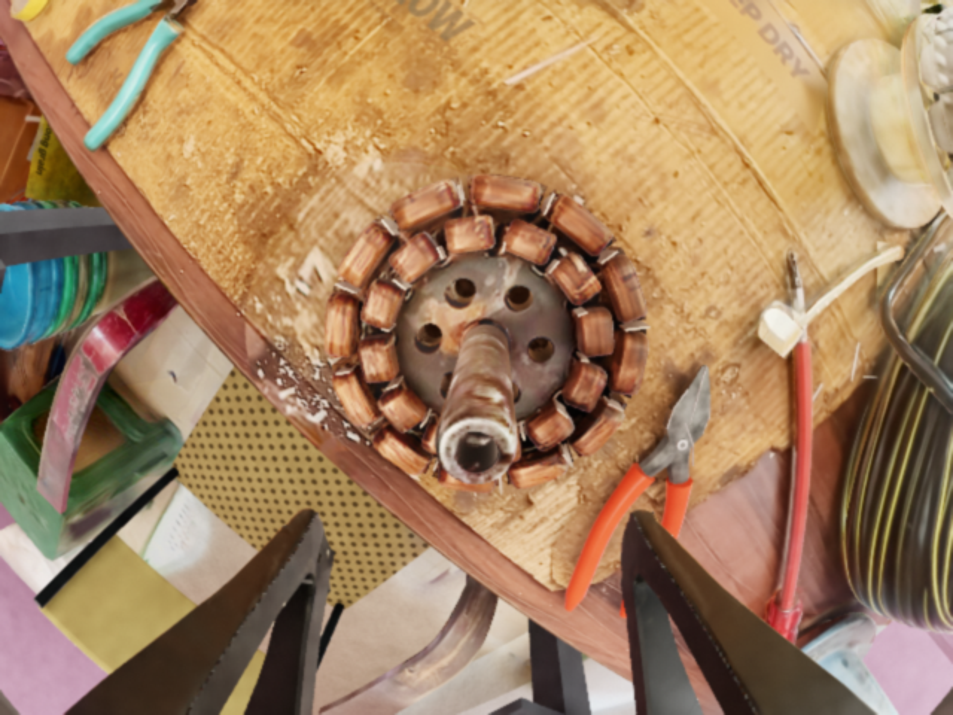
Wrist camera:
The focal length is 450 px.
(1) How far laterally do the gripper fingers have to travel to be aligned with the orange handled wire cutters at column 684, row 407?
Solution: 10.7 centimeters to the right
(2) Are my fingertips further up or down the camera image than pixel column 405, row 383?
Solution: down
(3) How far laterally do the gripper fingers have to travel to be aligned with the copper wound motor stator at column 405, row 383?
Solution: 2.8 centimeters to the left
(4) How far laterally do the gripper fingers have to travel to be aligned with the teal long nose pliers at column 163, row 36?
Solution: 18.2 centimeters to the left
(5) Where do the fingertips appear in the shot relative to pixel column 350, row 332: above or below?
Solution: below
